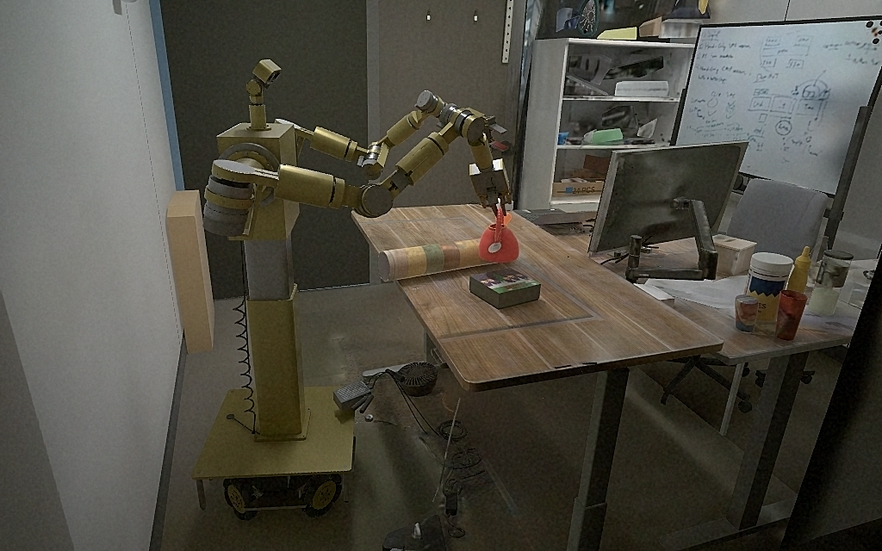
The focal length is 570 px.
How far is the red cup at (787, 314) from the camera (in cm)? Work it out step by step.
Real size ≈ 14.5 cm
Endpoints: (779, 338), (795, 291)
Size in the image = √((795 − 779)² + (338 − 291)²) = 50 px
Distance from the camera = focal length × real size / size in the image = 570 × 14.5 / 50 = 165.3 cm
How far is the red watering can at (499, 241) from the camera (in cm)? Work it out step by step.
Real size ≈ 16.1 cm
Endpoints: (499, 208), (499, 262)
Size in the image = 262 − 208 = 54 px
Distance from the camera = focal length × real size / size in the image = 570 × 16.1 / 54 = 169.9 cm
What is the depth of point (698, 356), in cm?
287.4
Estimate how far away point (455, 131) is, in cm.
142.6
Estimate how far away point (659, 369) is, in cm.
305.5
